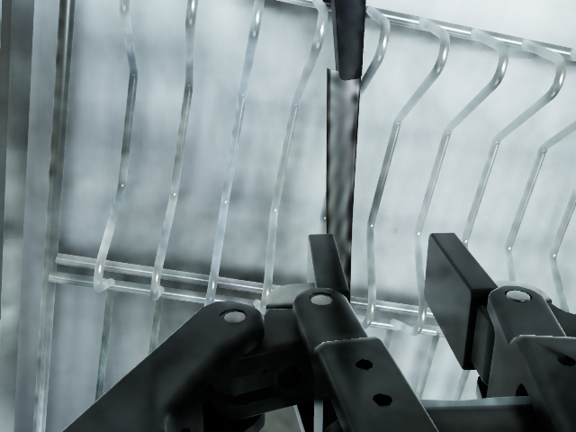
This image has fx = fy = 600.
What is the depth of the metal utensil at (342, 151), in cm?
26.0
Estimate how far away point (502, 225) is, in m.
0.317
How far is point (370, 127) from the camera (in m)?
0.294
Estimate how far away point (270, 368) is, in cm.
12.0
